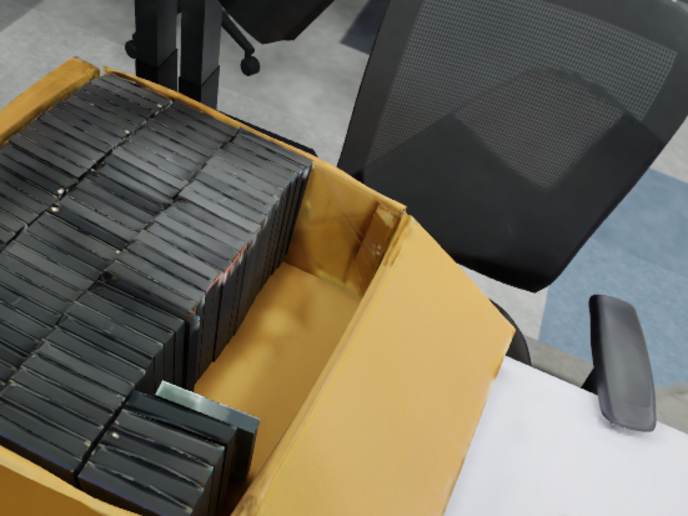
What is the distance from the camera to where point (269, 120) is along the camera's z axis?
2195mm

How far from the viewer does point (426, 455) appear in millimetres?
681

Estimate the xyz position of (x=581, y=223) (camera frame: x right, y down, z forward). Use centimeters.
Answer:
(37.2, -5.5, 105.5)

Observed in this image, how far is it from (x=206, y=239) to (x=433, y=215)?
1.738 ft

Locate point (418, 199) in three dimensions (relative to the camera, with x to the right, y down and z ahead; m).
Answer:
(0.123, -0.096, 1.105)

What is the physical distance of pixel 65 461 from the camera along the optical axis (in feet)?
1.709

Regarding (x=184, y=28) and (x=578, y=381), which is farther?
(x=578, y=381)

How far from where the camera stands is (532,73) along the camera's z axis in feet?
3.007

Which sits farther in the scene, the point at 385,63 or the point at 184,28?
the point at 184,28

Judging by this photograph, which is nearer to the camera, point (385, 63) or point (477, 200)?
point (385, 63)

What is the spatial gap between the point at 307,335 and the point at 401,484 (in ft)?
0.856

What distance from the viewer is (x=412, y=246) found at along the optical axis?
29.56 inches

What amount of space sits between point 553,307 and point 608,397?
108.8 centimetres

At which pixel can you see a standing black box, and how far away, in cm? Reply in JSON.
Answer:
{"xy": [209, 431], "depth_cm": 56.4}

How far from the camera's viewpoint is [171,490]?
1.732 feet

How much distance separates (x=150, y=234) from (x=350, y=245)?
0.893ft

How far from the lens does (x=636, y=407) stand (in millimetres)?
894

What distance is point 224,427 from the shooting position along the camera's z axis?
0.569 m
